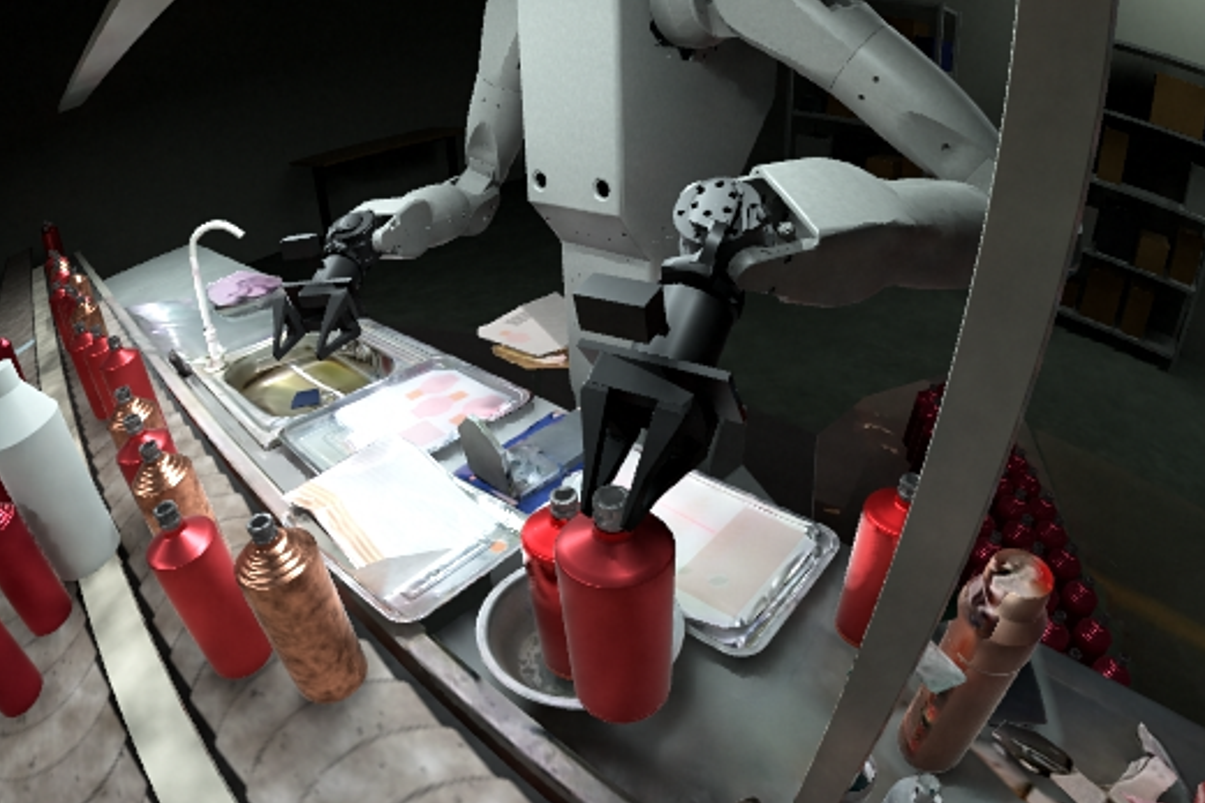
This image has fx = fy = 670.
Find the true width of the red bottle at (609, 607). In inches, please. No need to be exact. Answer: 3 in
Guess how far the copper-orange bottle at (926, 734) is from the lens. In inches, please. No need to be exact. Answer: 21 in
